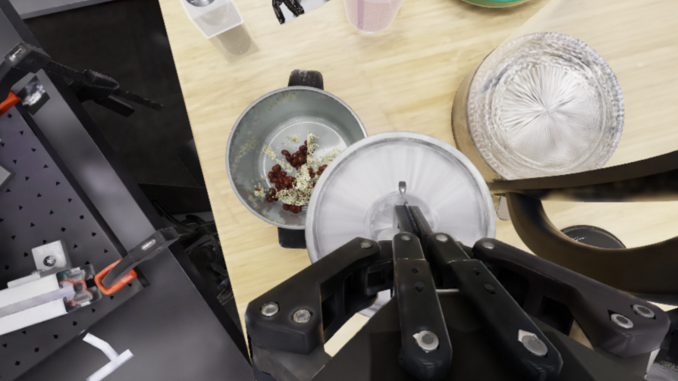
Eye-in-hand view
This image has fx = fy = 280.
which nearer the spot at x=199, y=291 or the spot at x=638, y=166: The spot at x=638, y=166.
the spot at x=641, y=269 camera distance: 5.1 inches.
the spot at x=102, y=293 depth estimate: 14.3 inches.
